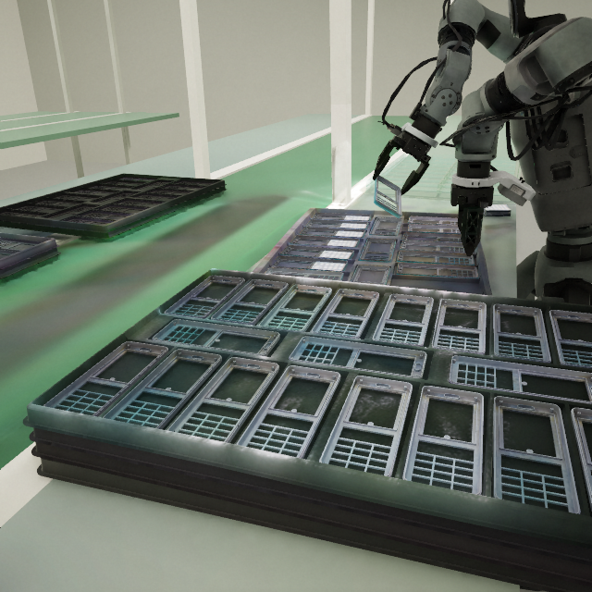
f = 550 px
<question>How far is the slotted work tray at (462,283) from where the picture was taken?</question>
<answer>I'd estimate 0.887 meters.</answer>
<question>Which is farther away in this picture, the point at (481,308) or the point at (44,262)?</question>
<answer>Probably the point at (44,262).</answer>
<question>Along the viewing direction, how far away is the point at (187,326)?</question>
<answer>0.644 meters, roughly.</answer>
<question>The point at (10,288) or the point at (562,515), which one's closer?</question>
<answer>I'd say the point at (562,515).</answer>
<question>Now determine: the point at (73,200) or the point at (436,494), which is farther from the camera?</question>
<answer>The farther one is the point at (73,200).</answer>
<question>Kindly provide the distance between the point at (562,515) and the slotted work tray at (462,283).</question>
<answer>Around 0.567 meters, point to point.</answer>
